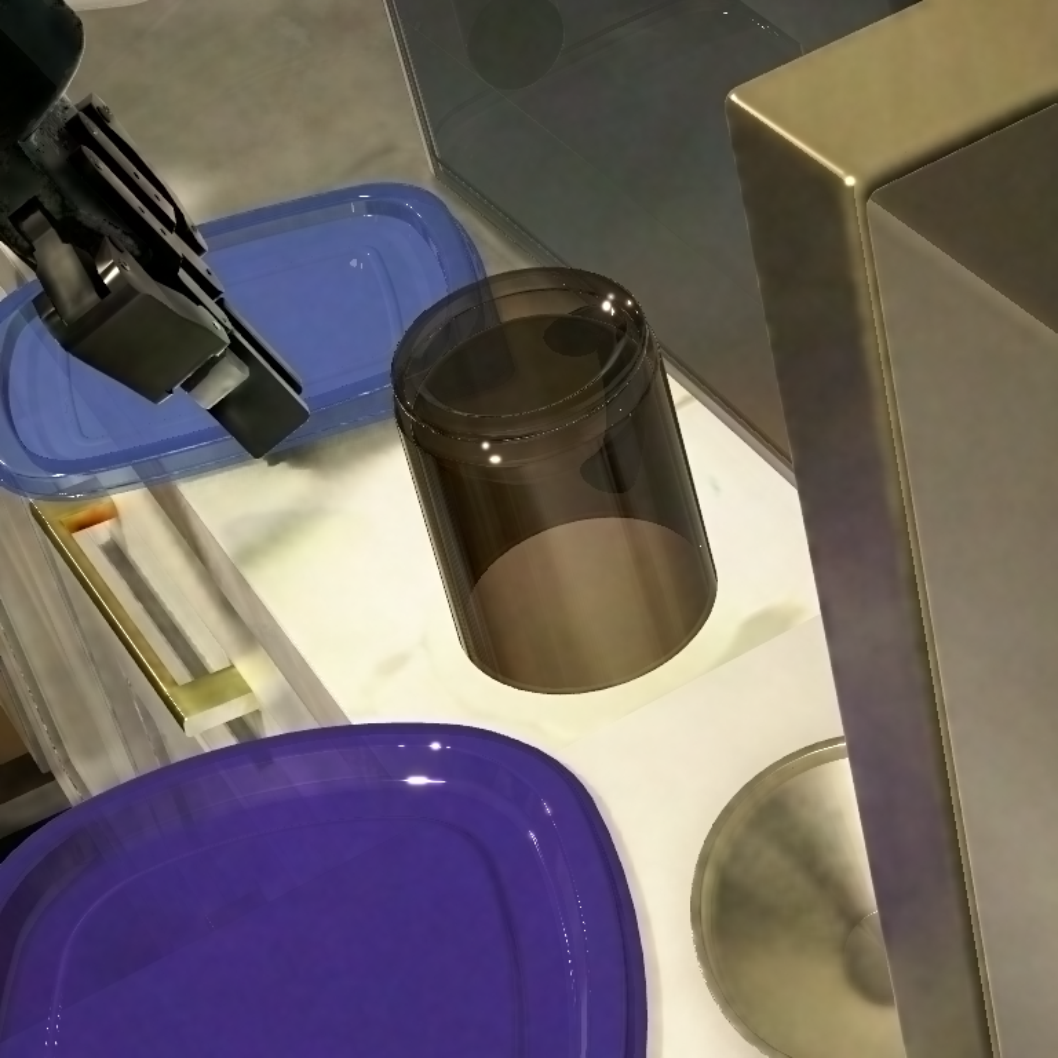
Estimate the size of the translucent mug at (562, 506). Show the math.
True size ≈ 11.1 cm
Edges: (496, 274), (614, 687)
Apparent size = √((614 - 496)² + (687 - 274)²) = 430 px
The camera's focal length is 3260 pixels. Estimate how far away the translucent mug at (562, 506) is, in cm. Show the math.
Depth = focal length × true size / apparent size = 3260 × 11.1 / 430 = 84.2 cm
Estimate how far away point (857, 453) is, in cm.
47.7
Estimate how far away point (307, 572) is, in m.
0.913
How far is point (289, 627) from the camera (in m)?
0.897
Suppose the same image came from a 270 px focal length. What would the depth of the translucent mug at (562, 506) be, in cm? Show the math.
Depth = focal length × true size / apparent size = 270 × 11.1 / 430 = 7.0 cm
